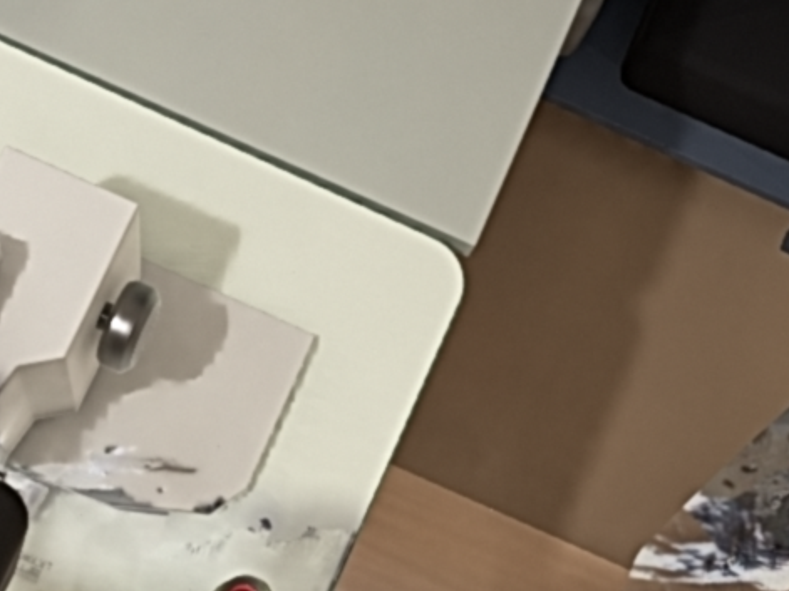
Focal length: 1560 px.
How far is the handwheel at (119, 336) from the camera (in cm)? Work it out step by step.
True size ≈ 8.6 cm
Edge pixels: (106, 366), (143, 282)
Size in pixels = √((143 − 106)² + (366 − 282)²) = 92 px
Distance from the camera = focal length × true size ÷ size in pixels = 1560 × 8.6 ÷ 92 = 145.8 cm
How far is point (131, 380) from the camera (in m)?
1.618
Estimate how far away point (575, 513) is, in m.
2.366
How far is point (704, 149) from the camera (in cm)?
233.2
